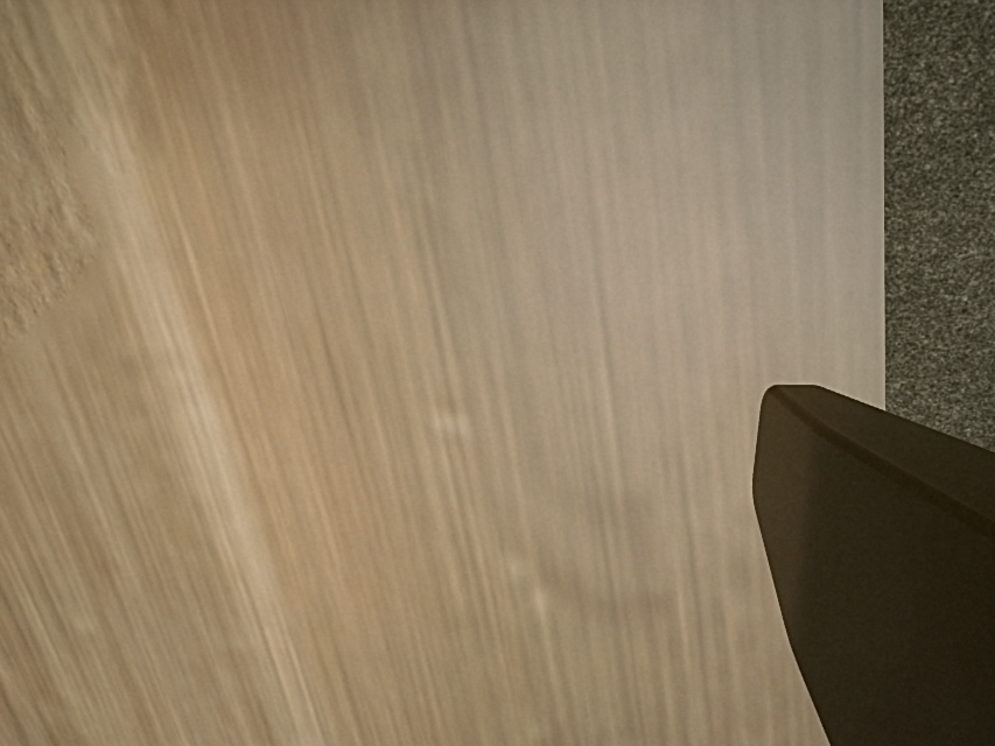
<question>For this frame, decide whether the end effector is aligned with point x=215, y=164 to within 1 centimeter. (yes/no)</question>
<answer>No</answer>
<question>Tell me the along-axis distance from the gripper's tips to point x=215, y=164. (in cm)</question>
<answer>About 11.3 centimeters</answer>
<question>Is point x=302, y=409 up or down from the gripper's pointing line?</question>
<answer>Down</answer>
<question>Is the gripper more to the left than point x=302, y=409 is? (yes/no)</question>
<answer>No</answer>
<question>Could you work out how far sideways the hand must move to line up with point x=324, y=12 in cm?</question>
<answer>0.5 centimeters to the left</answer>
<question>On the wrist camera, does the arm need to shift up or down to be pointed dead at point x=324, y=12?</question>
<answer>Up</answer>
